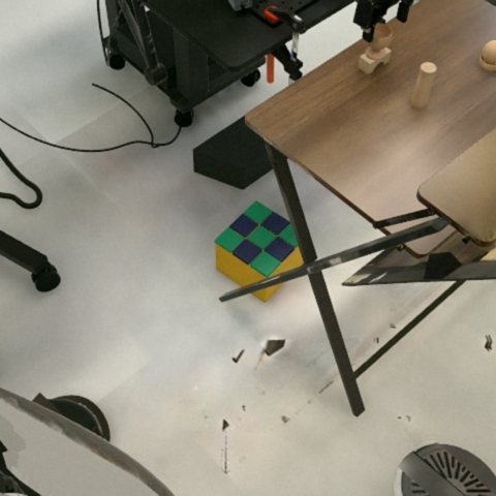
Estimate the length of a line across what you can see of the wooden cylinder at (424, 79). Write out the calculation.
Physical size ≈ 9.1 cm
Edges: (417, 107), (429, 63)
Size in the image = √((429 - 417)² + (107 - 63)²) = 46 px
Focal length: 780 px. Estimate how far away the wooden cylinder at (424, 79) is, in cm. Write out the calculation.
Depth = focal length · physical size / size in the image = 780 · 9.1 / 46 = 154.3 cm
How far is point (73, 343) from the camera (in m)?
2.028
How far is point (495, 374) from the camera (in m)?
1.933
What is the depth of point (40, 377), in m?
1.974
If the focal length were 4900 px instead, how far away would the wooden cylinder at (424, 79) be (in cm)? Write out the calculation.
Depth = focal length · physical size / size in the image = 4900 · 9.1 / 46 = 969.3 cm
